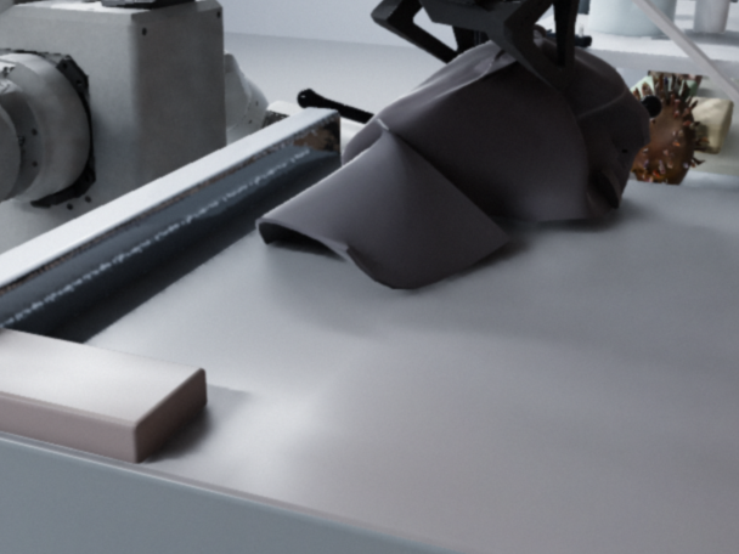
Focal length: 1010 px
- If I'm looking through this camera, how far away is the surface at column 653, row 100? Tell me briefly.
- 94.3 cm, roughly.
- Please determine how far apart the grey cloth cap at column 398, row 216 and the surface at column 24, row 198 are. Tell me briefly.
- roughly 62.4 cm
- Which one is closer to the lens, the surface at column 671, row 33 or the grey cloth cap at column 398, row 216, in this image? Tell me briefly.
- Looks like the grey cloth cap at column 398, row 216.
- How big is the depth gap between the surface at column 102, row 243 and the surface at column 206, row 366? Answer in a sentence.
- Depth difference is 7.5 cm.
